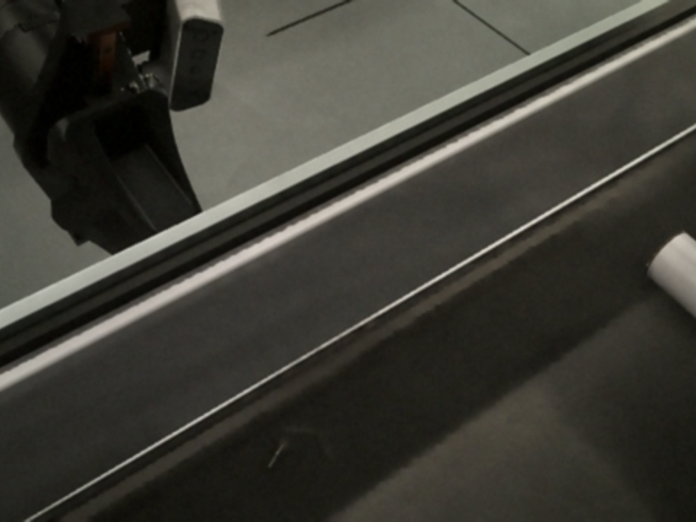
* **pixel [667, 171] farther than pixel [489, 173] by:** 19 cm
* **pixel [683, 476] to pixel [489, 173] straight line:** 19 cm
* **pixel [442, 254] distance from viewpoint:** 51 cm
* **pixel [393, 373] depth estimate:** 55 cm
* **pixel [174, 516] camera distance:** 49 cm
